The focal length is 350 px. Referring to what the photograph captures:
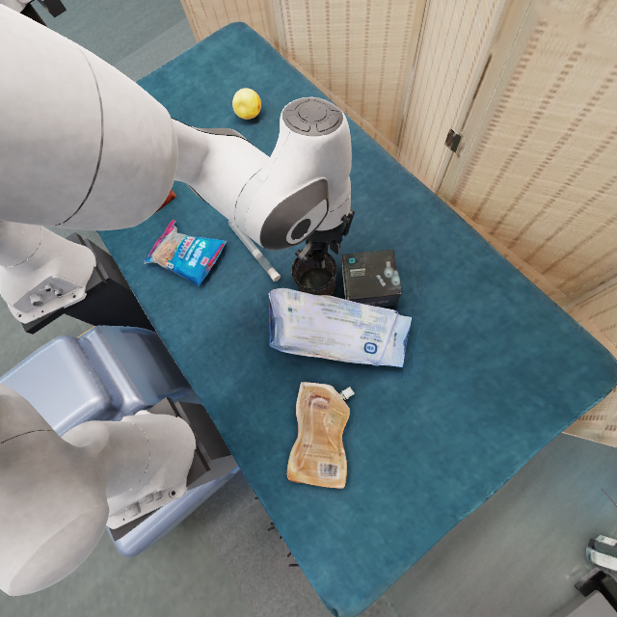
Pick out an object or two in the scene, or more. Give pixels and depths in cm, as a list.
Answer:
- black box (369,281): 69.4 cm
- clear tube (240,233): 82.0 cm
- orange pouch (317,444): 65.2 cm
- yellow lemon (249,108): 90.1 cm

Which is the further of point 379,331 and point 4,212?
point 379,331

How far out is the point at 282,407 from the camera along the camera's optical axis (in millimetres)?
702

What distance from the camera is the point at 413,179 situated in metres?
0.839

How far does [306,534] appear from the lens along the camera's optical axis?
2.058 feet

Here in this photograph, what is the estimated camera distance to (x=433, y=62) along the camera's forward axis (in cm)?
84.4

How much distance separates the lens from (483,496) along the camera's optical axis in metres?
0.617

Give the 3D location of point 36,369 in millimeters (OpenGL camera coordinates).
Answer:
(-588, -132, -752)

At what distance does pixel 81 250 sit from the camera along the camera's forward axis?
82.1cm

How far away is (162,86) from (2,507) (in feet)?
3.658

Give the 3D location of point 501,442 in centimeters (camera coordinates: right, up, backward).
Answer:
(35.5, -24.7, -64.1)

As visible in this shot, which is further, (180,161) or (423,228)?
(423,228)

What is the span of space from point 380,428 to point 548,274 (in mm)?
764

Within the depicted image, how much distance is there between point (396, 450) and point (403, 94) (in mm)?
1054

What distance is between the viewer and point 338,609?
1.927 ft

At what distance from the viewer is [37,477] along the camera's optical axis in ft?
1.098

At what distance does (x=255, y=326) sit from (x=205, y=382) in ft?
0.515

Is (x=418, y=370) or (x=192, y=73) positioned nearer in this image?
(x=418, y=370)
